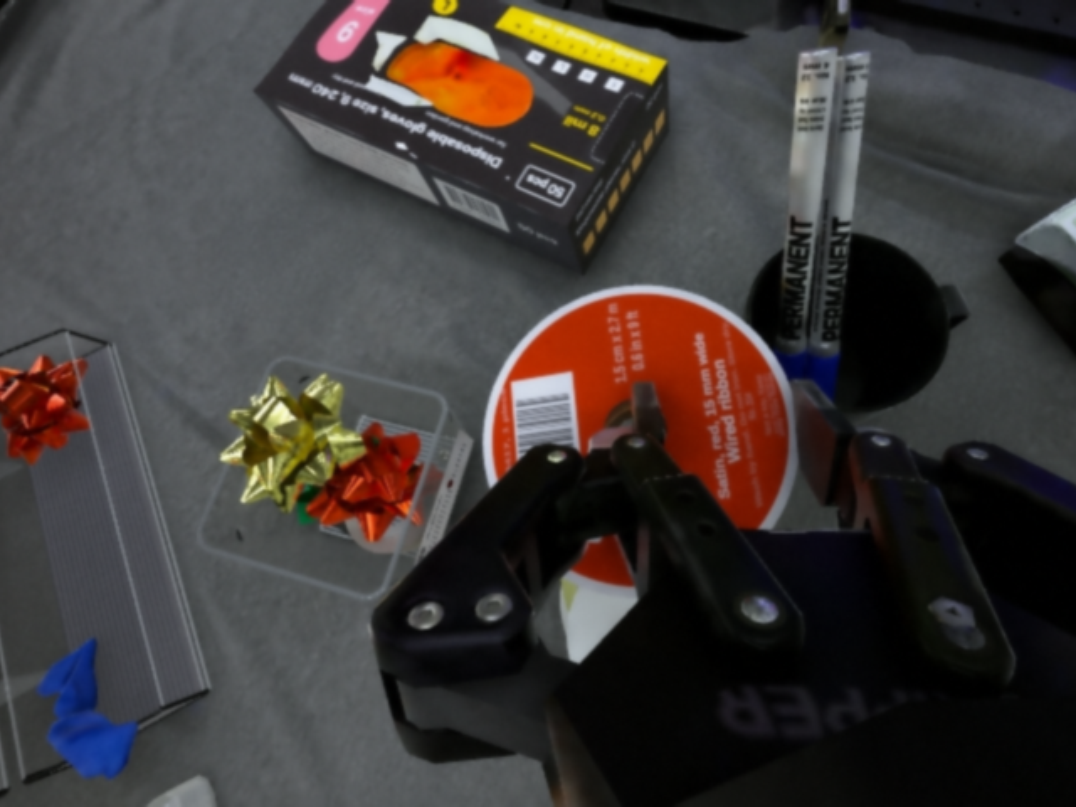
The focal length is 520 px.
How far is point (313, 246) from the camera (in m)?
0.379
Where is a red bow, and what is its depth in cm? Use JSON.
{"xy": [34, 390], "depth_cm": 33.2}
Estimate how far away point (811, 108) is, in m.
0.188
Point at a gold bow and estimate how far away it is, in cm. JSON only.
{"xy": [281, 436], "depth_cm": 23.8}
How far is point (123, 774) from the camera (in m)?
0.297
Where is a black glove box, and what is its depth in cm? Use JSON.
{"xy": [567, 128], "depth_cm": 31.7}
